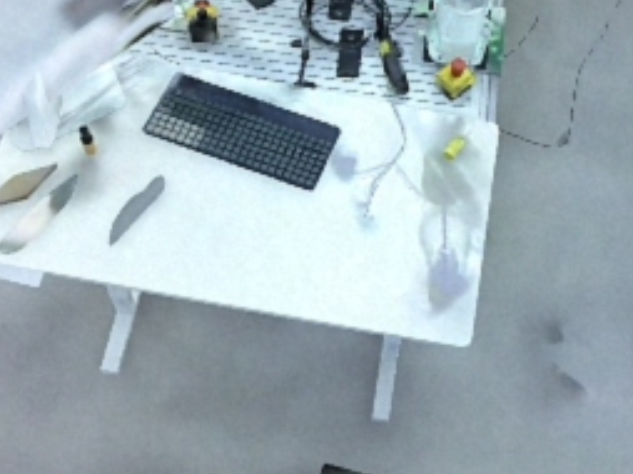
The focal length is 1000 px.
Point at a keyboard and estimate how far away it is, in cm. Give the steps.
Position in the image: (287, 133)
Edges: (159, 102), (326, 159)
Size in the image = √((326 − 159)² + (159 − 102)²) = 176 px
Physical size ≈ 42.2 cm
Distance from the camera = focal length × physical size ÷ size in the image = 1000 × 42.2 ÷ 176 = 239.8 cm
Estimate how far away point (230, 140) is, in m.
2.336
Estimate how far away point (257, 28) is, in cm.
262.5
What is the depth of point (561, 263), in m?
3.249
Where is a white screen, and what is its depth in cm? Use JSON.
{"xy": [56, 18], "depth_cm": 208.7}
